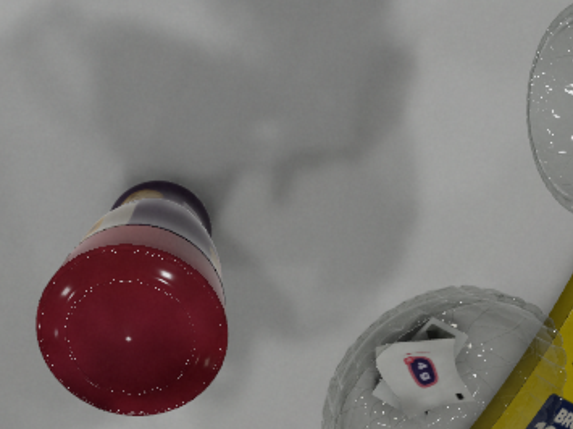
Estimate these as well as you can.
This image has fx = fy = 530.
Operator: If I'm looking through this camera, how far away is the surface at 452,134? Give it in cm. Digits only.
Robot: 26.1
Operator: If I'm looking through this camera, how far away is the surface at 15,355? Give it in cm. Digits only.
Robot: 24.7
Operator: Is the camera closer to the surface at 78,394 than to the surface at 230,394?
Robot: Yes
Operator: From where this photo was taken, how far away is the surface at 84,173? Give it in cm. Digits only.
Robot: 23.4
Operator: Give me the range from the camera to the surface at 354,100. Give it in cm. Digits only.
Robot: 24.9
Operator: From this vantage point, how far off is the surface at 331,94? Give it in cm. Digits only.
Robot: 24.6
